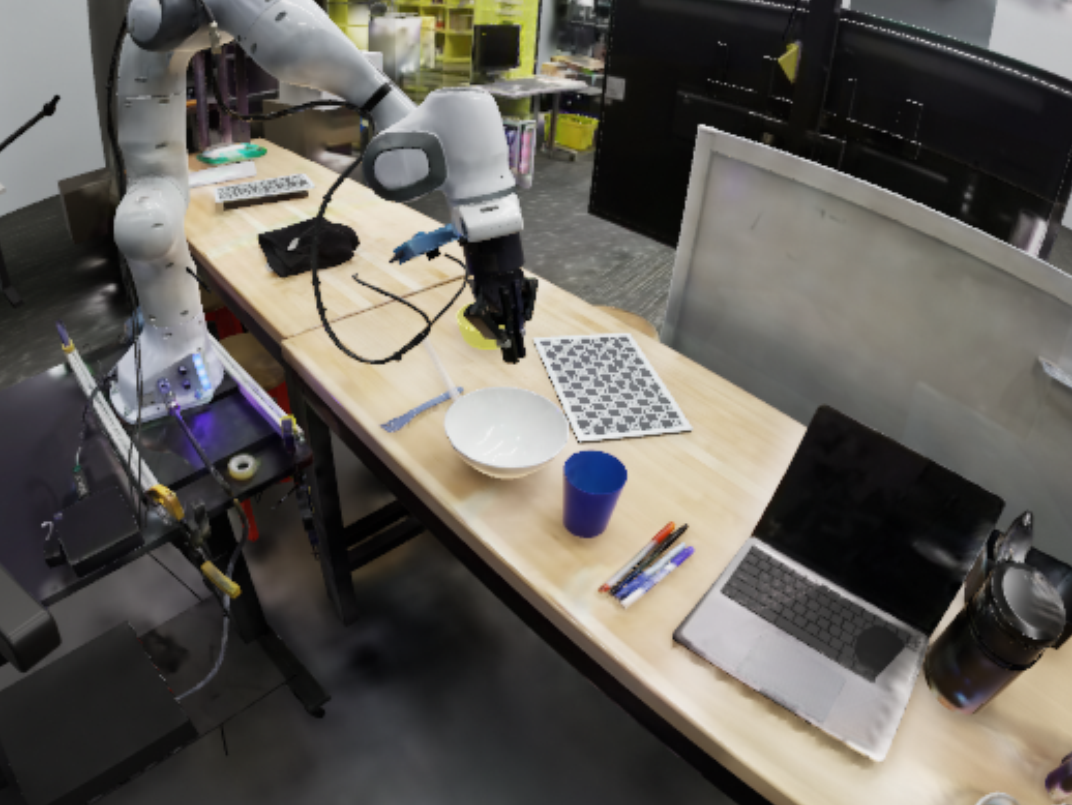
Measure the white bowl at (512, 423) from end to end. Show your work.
Physical size ≈ 17.6 cm
Edges: (445, 432), (569, 432)
Size in pixels = 569 − 445 = 124 px
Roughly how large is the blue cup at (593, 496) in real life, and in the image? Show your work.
Physical size ≈ 11.6 cm
Edges: (592, 538), (595, 451)
Size in pixels = √((595 − 592)² + (538 − 451)²) = 87 px
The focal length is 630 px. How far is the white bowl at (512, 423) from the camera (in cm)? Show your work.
Distance from the camera = focal length × physical size ÷ size in pixels = 630 × 17.6 ÷ 124 = 89.4 cm
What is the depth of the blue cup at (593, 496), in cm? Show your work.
Distance from the camera = focal length × physical size ÷ size in pixels = 630 × 11.6 ÷ 87 = 84.0 cm
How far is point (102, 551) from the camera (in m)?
0.74
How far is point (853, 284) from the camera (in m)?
1.04
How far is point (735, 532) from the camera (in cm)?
83.5
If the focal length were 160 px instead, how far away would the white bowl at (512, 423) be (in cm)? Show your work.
Distance from the camera = focal length × physical size ÷ size in pixels = 160 × 17.6 ÷ 124 = 22.7 cm
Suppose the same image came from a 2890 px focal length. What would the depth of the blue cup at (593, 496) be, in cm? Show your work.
Distance from the camera = focal length × physical size ÷ size in pixels = 2890 × 11.6 ÷ 87 = 385.3 cm
